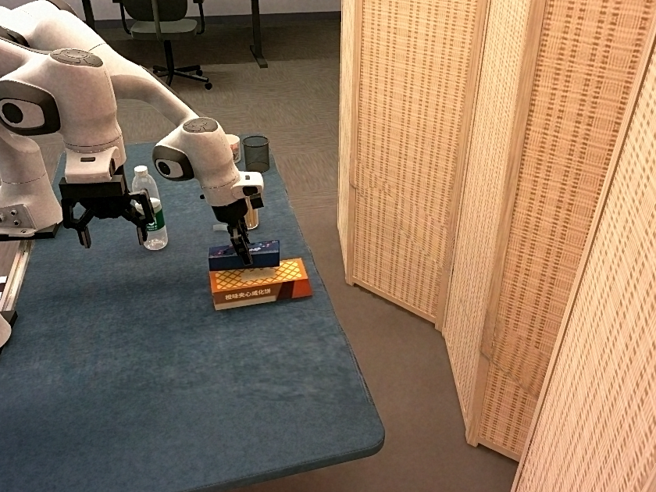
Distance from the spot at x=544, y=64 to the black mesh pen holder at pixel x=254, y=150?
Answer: 0.97 metres
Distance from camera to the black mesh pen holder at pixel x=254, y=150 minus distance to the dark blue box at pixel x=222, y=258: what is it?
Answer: 0.57 metres
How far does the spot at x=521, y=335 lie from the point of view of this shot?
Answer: 1.68 metres
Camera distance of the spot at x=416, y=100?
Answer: 2.04 metres
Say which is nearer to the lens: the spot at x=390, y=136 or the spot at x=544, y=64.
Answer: the spot at x=544, y=64
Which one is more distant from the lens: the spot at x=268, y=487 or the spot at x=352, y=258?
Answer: the spot at x=352, y=258
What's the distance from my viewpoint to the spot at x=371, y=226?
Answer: 2.46 metres
